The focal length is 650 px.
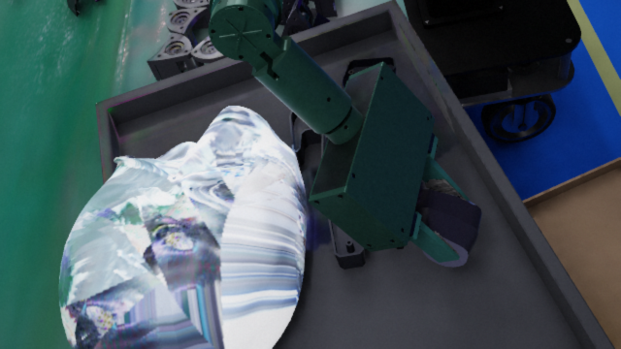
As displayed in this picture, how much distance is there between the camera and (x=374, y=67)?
24.04 inches

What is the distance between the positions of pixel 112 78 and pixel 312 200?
586mm

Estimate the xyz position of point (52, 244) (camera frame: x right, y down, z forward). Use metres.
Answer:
(-0.333, 0.091, 0.839)

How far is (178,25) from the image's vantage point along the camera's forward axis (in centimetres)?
99.4

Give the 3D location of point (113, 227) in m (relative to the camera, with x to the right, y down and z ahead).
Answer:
(-0.195, 0.052, 0.640)

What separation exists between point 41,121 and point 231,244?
51.8cm

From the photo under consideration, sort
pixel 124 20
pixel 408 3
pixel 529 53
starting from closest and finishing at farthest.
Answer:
pixel 124 20, pixel 529 53, pixel 408 3

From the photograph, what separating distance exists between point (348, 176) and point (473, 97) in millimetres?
933

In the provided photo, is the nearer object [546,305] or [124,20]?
[546,305]

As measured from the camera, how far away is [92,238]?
637mm

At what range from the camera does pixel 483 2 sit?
4.558 ft

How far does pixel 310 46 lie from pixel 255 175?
304 millimetres

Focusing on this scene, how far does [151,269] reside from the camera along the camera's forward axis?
60.6cm

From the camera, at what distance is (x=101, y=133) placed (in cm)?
87.8

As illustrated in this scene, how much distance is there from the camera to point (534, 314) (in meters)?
0.656

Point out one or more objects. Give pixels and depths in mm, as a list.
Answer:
- plastic bag (154, 239): 626 mm

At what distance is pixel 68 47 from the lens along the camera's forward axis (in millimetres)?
1084
